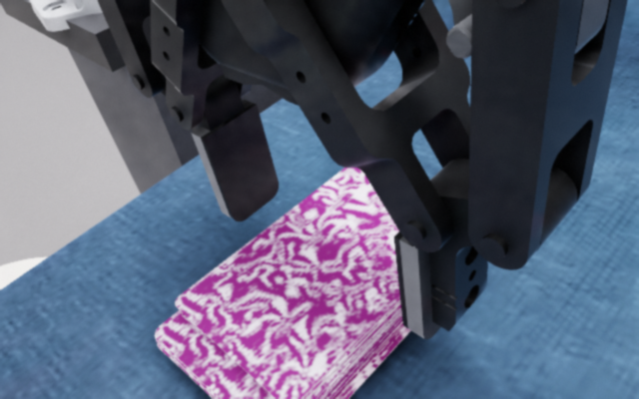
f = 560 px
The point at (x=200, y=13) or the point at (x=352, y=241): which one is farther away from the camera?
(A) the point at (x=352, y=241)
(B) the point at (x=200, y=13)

A

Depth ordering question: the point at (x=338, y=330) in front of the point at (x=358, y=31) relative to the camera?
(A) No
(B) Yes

A

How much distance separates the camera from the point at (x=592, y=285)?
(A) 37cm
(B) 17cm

B

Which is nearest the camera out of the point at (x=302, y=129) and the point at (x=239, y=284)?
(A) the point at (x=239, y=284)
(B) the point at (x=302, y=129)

A

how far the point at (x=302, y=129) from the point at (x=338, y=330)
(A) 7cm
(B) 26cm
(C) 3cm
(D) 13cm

D

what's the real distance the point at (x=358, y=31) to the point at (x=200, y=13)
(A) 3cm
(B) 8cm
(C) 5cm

C

